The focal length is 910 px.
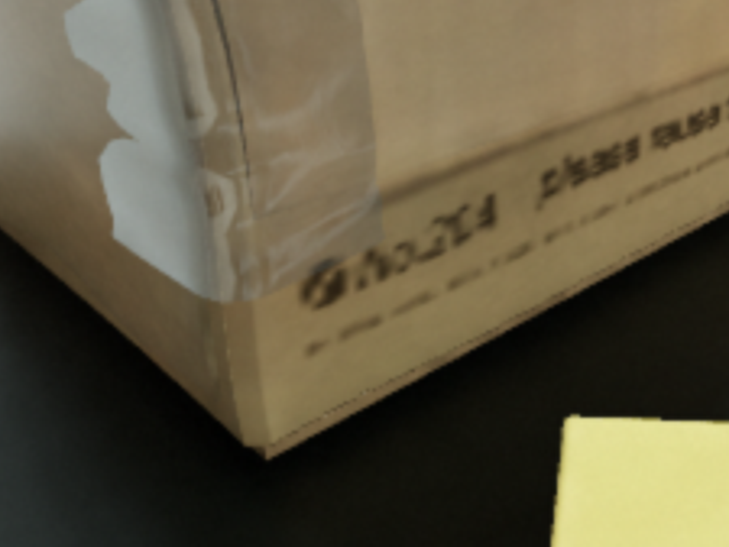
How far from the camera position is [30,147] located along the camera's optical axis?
0.562ft

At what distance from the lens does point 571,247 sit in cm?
16.8

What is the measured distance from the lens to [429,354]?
155mm

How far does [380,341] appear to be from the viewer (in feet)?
0.482

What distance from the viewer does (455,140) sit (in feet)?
0.465

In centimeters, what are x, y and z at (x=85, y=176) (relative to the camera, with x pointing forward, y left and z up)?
(15.1, 4.2, 1.6)

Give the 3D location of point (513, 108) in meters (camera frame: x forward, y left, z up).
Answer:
(0.147, -0.025, 0.027)

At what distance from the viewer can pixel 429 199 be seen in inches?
5.62

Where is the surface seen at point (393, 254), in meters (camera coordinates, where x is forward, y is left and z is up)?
(0.142, -0.005, 0.003)

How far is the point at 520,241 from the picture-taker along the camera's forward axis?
0.159 meters

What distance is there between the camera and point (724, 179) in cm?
19.3

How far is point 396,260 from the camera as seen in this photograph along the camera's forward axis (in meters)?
0.143
